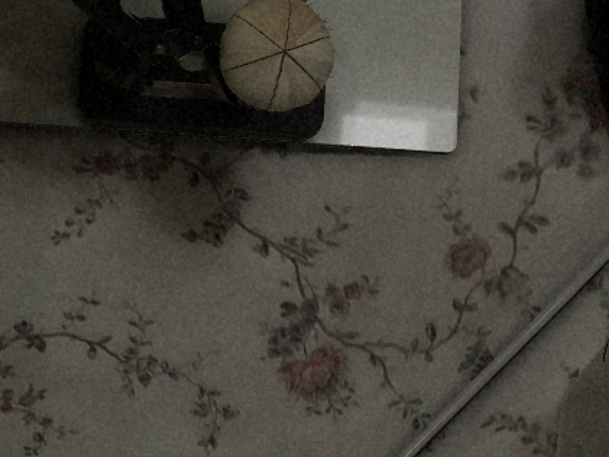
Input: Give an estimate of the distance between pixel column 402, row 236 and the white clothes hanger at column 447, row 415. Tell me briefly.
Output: Roughly 10.4 cm.
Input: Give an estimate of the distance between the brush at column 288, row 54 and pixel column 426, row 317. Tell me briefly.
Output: Roughly 24.4 cm.
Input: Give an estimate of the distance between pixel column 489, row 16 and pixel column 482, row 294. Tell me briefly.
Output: Roughly 16.3 cm.
